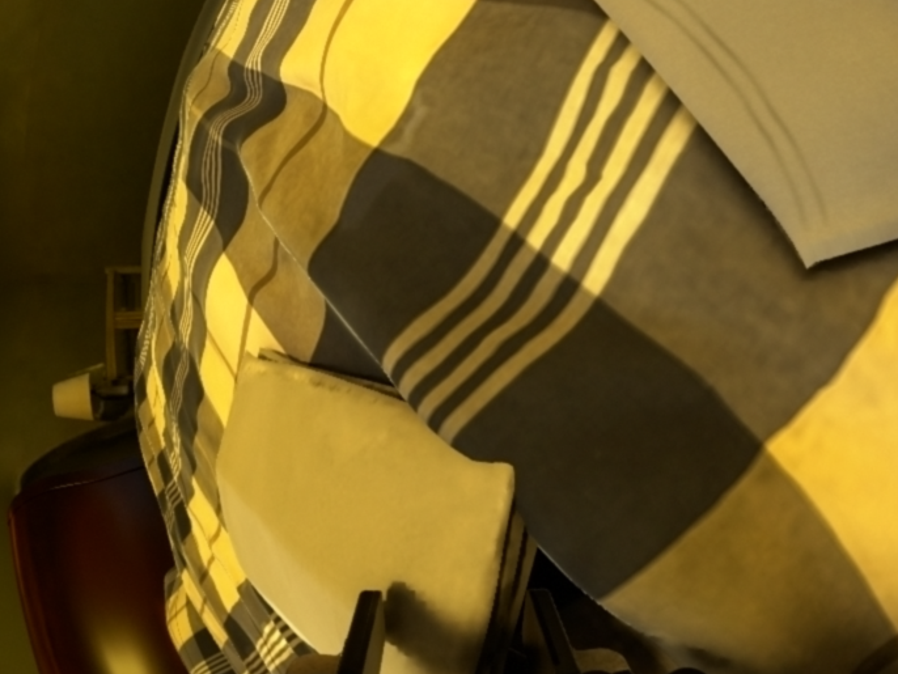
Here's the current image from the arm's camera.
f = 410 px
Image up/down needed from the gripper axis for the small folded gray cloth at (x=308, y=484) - Up
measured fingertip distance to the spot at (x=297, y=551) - 2.8 inches
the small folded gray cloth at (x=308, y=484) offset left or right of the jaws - Left by 2.3 inches
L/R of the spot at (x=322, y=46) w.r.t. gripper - Left
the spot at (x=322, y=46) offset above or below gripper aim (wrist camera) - Up by 9.2 inches
